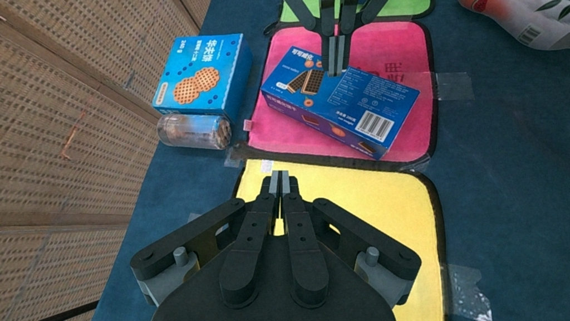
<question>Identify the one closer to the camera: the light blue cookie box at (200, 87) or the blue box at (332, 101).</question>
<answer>blue box</answer>
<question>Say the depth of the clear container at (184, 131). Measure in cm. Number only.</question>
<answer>31.6</answer>
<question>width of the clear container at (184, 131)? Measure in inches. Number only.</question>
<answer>2.2</answer>
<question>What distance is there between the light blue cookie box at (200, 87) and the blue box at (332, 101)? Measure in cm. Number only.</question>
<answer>23.1</answer>
